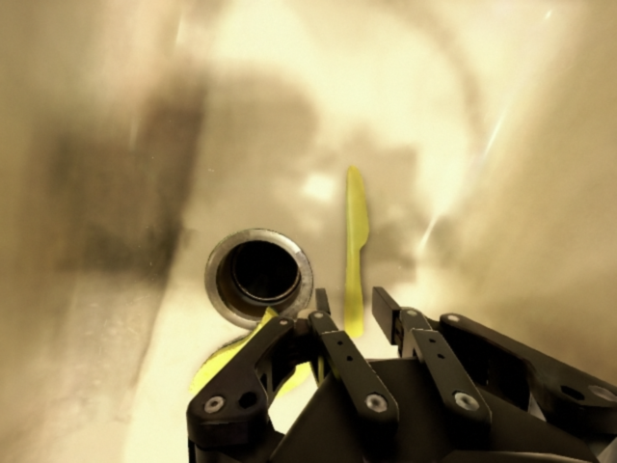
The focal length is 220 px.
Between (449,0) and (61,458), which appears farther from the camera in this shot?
(61,458)

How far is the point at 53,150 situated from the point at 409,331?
27.5 centimetres

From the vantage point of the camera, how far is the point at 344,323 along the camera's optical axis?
0.229 metres

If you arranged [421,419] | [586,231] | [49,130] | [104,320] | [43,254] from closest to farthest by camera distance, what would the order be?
[421,419] → [586,231] → [49,130] → [43,254] → [104,320]

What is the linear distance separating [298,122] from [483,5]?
0.569 ft

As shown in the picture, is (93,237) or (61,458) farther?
(61,458)

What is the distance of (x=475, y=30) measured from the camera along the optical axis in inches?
7.15

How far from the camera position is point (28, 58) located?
14.5 centimetres

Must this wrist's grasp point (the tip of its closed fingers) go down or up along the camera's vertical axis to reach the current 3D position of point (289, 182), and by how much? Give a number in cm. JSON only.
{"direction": "up", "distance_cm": 9.8}

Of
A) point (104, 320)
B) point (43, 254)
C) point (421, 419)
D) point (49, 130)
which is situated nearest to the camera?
point (421, 419)

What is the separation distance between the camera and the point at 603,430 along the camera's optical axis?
0.210 ft

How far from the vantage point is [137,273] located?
224 mm

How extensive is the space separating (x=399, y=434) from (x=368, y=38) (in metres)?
0.253

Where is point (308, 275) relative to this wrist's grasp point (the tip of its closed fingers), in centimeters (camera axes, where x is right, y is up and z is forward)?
(-2.9, 0.6, 6.6)

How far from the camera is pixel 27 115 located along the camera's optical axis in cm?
15.3

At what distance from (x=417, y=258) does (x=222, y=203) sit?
20.1cm

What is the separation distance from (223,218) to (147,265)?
0.302ft

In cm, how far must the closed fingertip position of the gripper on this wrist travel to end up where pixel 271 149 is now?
15.0

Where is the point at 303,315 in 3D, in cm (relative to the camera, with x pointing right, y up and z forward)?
(-0.3, -4.8, 12.6)

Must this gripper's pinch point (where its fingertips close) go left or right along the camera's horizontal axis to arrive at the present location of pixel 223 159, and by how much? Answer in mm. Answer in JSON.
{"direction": "left", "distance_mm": 110}

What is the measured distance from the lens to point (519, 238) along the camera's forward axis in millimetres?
163

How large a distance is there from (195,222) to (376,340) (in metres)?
0.223

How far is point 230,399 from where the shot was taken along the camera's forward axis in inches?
2.64

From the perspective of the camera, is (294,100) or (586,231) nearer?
(586,231)

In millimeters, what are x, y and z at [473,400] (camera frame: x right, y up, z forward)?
(46, -47, 62)

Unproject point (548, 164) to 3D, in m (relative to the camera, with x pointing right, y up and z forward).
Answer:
(0.172, 0.048, 0.159)

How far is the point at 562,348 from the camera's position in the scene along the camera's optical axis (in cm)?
12.4
